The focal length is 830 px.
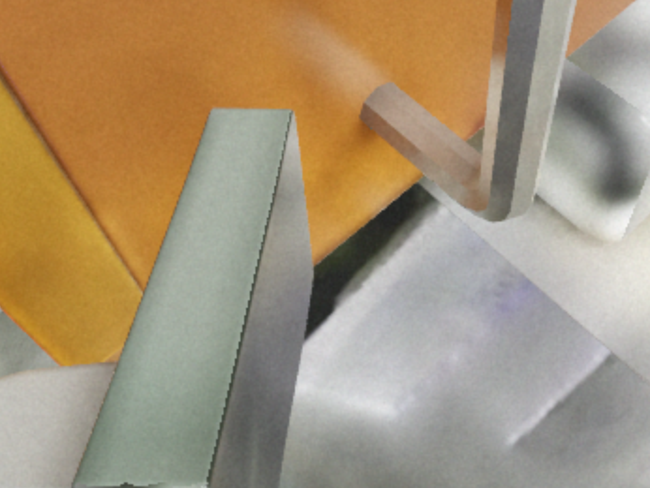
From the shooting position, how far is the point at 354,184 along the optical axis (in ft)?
0.572

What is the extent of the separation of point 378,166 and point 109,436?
0.432ft

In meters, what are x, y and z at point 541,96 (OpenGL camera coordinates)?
(0.029, 0.020, -0.109)

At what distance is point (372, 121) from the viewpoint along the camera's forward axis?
154 mm

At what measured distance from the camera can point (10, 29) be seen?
94 mm

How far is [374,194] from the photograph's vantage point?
0.184m

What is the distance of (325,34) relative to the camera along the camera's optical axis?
0.434 feet

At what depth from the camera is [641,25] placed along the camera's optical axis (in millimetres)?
604

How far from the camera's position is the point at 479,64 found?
0.177 metres

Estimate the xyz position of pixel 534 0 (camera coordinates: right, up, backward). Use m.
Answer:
(0.024, 0.028, -0.093)

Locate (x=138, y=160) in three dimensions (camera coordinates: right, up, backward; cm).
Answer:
(-2.6, 1.2, -12.3)

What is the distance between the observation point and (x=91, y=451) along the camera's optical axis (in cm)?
4.9

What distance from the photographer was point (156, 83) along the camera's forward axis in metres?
0.115
